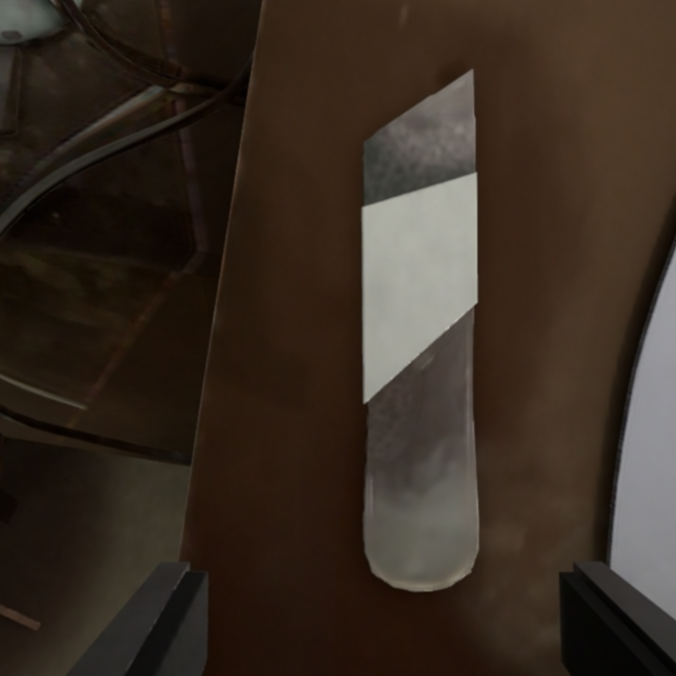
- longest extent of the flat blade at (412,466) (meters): 0.135
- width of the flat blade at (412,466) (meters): 0.030
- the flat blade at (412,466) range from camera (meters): 0.145
